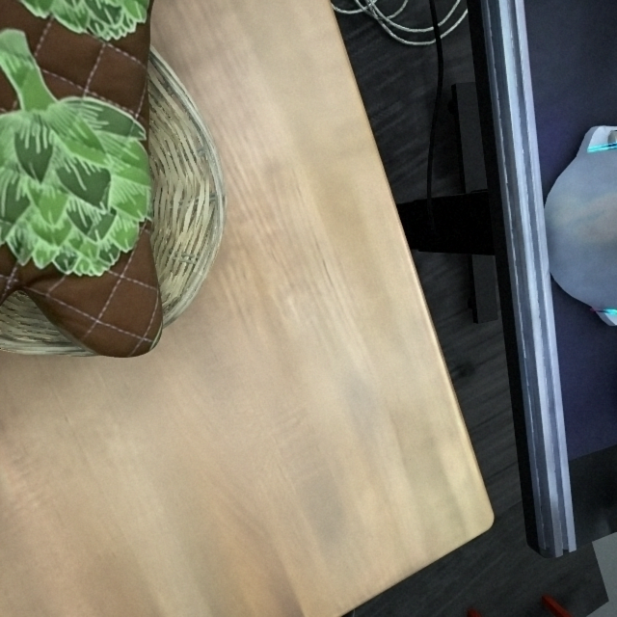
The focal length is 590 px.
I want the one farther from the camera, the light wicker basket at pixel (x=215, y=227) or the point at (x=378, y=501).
The point at (x=378, y=501)

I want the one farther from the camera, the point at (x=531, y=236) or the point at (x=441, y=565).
The point at (x=441, y=565)

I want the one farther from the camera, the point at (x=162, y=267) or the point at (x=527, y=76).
The point at (x=527, y=76)

